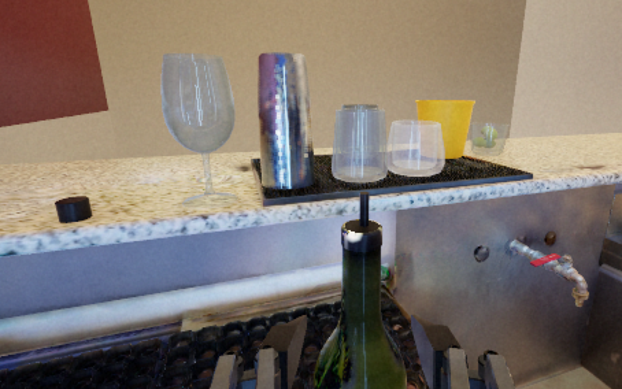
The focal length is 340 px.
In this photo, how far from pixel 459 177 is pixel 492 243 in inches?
10.70

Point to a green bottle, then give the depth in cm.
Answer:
(380, 369), 22.7 cm

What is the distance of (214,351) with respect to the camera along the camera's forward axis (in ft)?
1.91

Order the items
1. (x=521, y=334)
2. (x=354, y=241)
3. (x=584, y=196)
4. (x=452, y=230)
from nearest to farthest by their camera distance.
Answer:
(x=354, y=241) < (x=452, y=230) < (x=584, y=196) < (x=521, y=334)

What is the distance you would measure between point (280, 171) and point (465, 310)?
1.852ft

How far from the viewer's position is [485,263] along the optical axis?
2.378 ft

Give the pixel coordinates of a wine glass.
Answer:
[195, 119]

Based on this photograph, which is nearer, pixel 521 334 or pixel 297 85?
pixel 297 85

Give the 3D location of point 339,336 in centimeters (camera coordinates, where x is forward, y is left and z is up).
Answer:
(23.8, -2.2, -9.8)

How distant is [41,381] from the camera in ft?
1.78

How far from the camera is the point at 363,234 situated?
209 millimetres

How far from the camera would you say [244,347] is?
0.57 meters

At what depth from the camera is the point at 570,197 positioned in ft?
2.40

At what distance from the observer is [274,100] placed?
0.46 meters

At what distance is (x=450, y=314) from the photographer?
0.74 meters

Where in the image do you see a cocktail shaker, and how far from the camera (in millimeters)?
(285, 73), 447 millimeters

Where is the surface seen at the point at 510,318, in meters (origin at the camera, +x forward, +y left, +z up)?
(0.788, -0.499, -0.307)

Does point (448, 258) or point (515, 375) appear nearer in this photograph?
point (448, 258)

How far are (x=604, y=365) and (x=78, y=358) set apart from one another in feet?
3.93

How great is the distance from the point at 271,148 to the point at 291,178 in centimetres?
4.9
